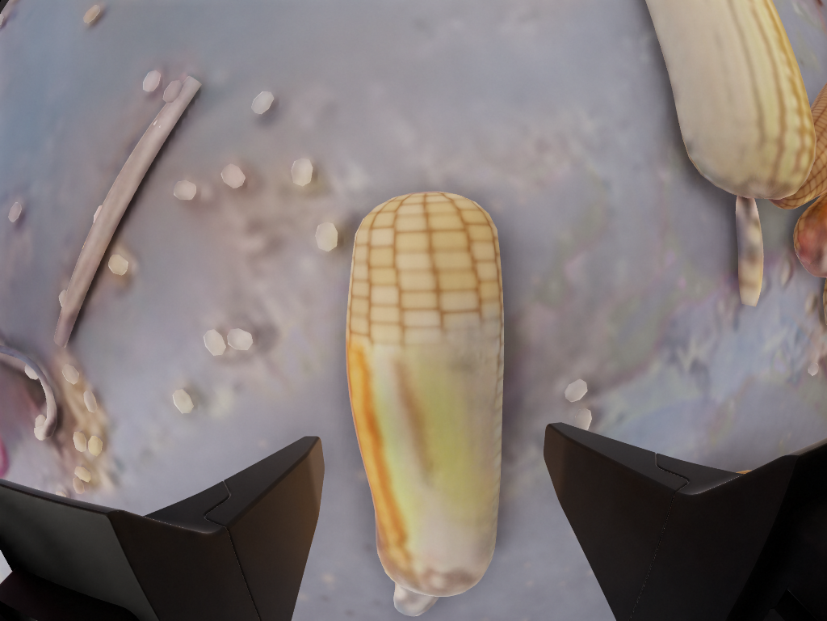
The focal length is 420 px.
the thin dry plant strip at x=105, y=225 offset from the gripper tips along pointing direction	1.4 in
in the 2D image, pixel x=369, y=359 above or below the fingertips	above
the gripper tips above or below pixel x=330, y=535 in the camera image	above
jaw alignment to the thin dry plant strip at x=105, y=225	4.6 in left, 2.5 in up
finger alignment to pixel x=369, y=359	0.7 in left, 0.9 in up
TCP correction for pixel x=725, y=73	3.8 in right, 4.5 in up
